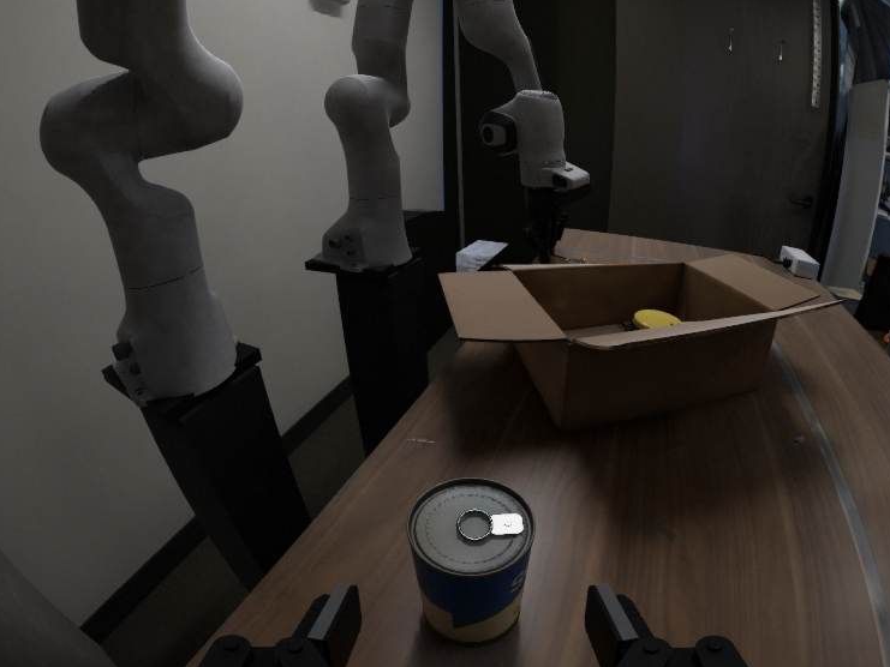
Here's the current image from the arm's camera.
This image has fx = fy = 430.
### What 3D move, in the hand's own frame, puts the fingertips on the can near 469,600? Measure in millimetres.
2mm to the left / 33mm down / 48mm forward

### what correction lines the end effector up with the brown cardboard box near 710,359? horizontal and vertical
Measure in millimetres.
258mm to the right / 74mm up

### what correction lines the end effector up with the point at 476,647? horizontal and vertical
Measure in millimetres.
2mm to the right / 98mm down

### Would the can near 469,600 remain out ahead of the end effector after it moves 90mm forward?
No

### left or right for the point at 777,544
Right

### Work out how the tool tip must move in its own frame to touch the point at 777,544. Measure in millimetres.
253mm to the right / 78mm down / 123mm forward

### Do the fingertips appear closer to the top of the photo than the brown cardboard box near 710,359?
No

